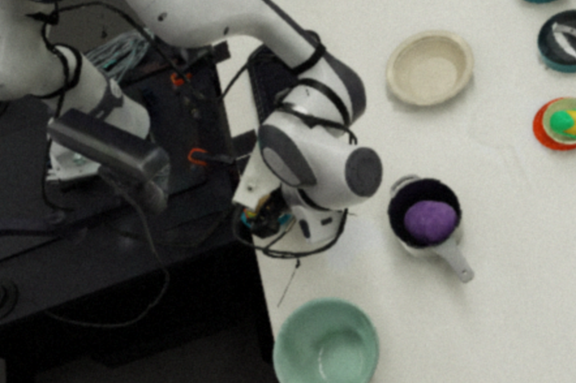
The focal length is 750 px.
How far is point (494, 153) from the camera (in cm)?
127.9
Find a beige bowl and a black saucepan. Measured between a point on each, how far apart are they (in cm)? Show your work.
Beige bowl: pixel (434, 59), depth ≈ 138.9 cm
Black saucepan: pixel (455, 259), depth ≈ 114.7 cm
Difference across the image ≈ 35.9 cm
Depth difference = 138.9 - 114.7 = 24.2 cm
Straight-line distance = √(difference across the image² + depth difference²) = √(35.9² + 24.2²) = 43.3 cm
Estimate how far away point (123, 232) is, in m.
1.39
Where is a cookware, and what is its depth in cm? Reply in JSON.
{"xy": [574, 37], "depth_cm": 127.7}
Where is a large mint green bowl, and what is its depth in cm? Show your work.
Position in the image: (330, 334)
Edges: (273, 352), (378, 352)
Span in the image = 378 - 273 = 105 px
Physical span ≈ 16.5 cm
Depth = focal length × physical span / span in the image = 750 × 16.5 / 105 = 117.9 cm
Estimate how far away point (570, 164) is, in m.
1.23
